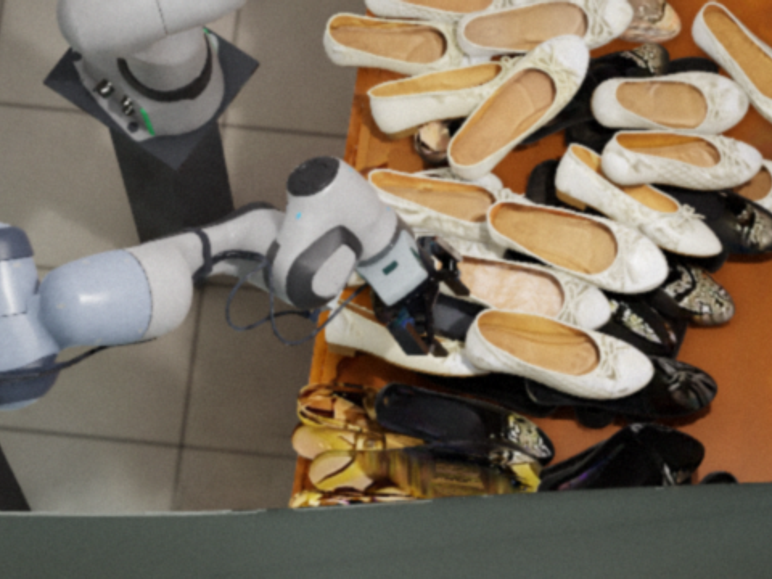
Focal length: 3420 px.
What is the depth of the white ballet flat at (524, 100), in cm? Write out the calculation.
True span ≈ 25.2 cm
Opposite edges: (455, 170), (585, 40)
Span in pixels = √((585 - 455)² + (170 - 40)²) = 184 px
Distance = focal length × true span / span in pixels = 3420 × 25.2 / 184 = 468.4 cm
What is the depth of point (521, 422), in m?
4.538
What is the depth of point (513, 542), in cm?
286.3
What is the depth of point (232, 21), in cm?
557.9
